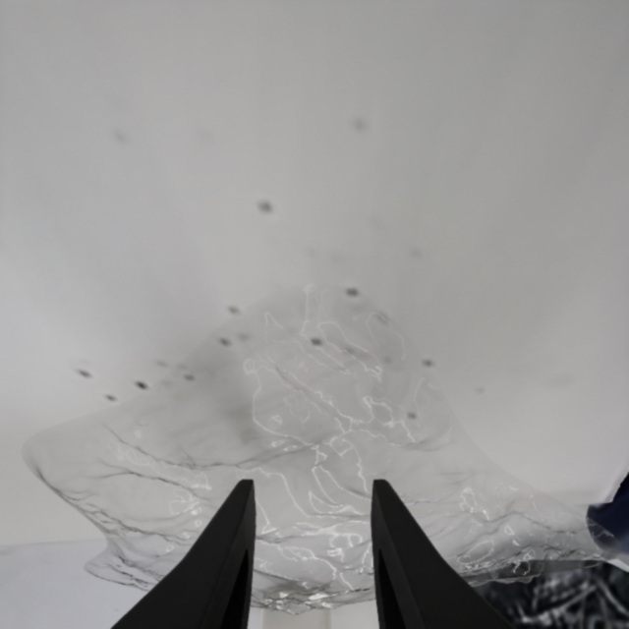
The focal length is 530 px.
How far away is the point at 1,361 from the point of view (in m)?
0.106

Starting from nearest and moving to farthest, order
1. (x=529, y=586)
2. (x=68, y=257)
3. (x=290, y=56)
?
(x=290, y=56) < (x=68, y=257) < (x=529, y=586)

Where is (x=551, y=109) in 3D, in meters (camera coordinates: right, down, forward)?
(0.030, -0.026, 0.067)

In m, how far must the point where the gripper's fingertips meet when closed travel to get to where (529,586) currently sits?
0.156

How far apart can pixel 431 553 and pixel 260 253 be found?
59 mm

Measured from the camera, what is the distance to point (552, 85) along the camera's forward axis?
65 mm

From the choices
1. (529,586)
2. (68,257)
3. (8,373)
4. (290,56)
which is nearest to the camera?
(290,56)

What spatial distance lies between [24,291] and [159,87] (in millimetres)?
47

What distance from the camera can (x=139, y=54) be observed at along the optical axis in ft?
0.203

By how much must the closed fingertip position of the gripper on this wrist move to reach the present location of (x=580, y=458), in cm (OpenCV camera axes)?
(7.0, -0.6, 1.3)

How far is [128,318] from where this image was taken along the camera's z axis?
0.318ft

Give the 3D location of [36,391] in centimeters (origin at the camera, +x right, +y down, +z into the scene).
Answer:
(-6.0, 1.7, 11.5)

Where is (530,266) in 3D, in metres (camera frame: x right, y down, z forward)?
(0.036, -0.008, 0.087)

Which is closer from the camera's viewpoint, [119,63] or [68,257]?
[119,63]

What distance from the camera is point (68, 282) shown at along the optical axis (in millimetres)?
90

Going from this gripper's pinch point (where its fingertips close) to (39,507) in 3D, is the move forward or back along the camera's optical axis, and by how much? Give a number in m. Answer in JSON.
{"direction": "forward", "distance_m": 0.037}

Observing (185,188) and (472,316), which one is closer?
(185,188)

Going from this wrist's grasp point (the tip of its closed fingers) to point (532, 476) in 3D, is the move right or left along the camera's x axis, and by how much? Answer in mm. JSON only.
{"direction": "right", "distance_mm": 61}

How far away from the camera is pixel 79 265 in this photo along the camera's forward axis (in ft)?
0.285

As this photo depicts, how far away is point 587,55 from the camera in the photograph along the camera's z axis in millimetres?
62

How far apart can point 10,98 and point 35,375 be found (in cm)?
6.3

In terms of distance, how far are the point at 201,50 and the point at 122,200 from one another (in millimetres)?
26

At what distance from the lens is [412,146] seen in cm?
7.1

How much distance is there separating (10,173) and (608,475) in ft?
0.517

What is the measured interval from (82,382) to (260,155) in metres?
0.069

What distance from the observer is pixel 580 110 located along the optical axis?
0.067m

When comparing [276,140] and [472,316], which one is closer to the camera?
[276,140]
